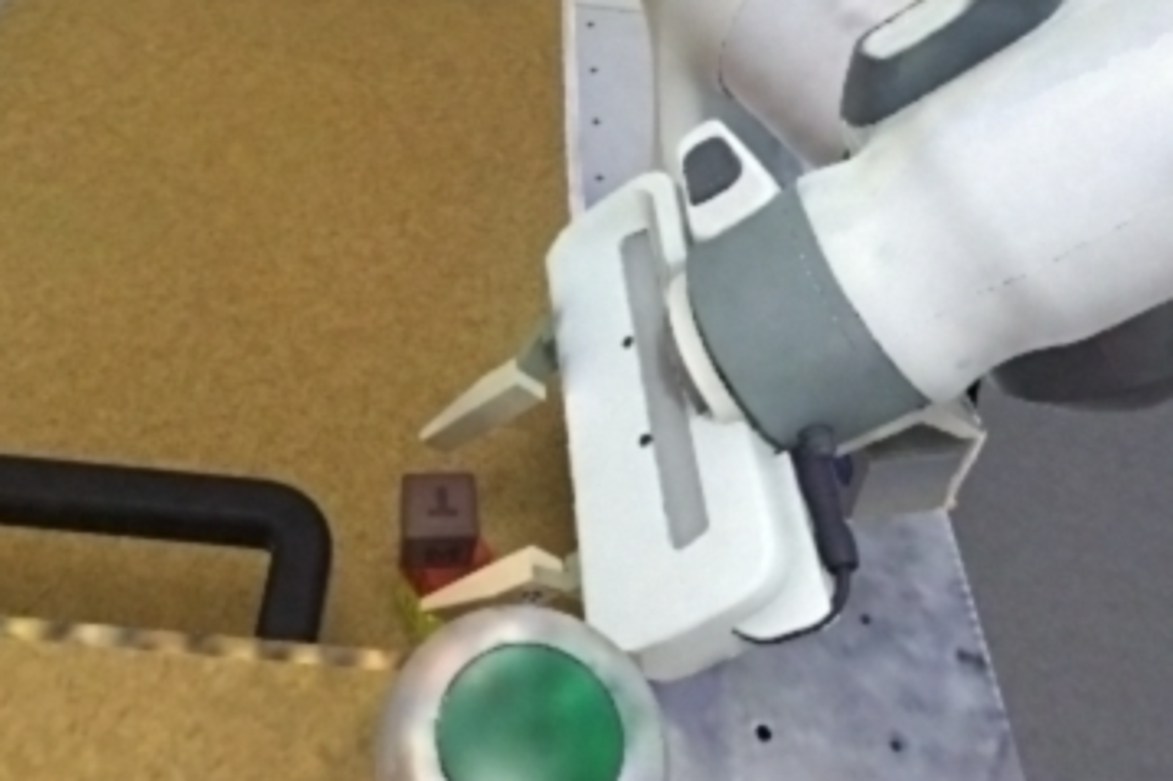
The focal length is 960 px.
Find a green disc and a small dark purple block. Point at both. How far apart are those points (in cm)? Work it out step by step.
Green disc: pixel (540, 753), depth ~ 22.0 cm
Small dark purple block: pixel (442, 514), depth ~ 42.5 cm
Offset in the image plane ~ 3.8 cm
Depth offset = 42.5 - 22.0 = 20.5 cm
Straight-line distance = sqrt(offset in the image plane**2 + depth offset**2) = sqrt(3.8**2 + 20.5**2) = 20.8 cm
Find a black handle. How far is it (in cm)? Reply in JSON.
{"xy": [253, 504], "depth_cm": 36.0}
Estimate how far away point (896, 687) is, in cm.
71.9
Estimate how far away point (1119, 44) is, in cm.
25.2
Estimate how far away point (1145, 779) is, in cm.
152.2
